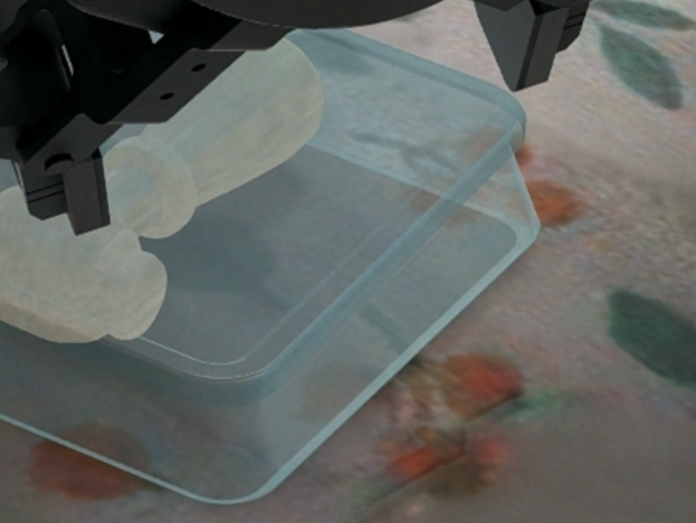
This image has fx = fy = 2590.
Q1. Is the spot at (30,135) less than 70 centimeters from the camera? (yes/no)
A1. yes

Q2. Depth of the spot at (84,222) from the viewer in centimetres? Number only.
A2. 46.6

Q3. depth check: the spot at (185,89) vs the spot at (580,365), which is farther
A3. spot at (580,365)

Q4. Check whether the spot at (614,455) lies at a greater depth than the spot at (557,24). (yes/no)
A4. yes

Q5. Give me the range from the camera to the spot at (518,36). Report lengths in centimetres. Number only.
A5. 46.8

